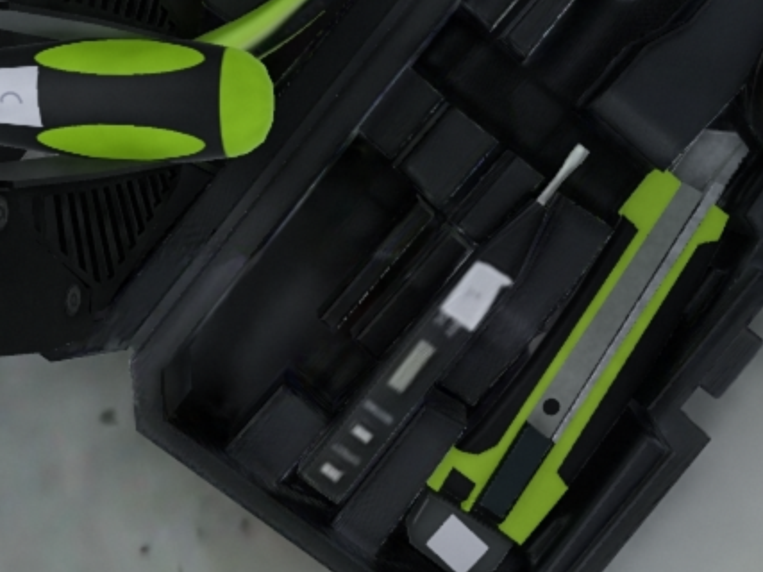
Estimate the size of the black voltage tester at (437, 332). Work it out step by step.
Physical size ≈ 13.0 cm
Opposite edges: (314, 487), (585, 148)
Size in pixels = √((585 − 314)² + (487 − 148)²) = 434 px
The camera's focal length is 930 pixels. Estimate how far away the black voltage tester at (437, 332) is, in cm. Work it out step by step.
Depth = focal length × physical size ÷ size in pixels = 930 × 13.0 ÷ 434 = 27.9 cm
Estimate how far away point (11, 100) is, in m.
0.19
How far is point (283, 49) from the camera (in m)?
0.29
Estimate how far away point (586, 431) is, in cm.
29.1
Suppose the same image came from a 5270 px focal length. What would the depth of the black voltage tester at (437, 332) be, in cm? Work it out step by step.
Depth = focal length × physical size ÷ size in pixels = 5270 × 13.0 ÷ 434 = 157.9 cm
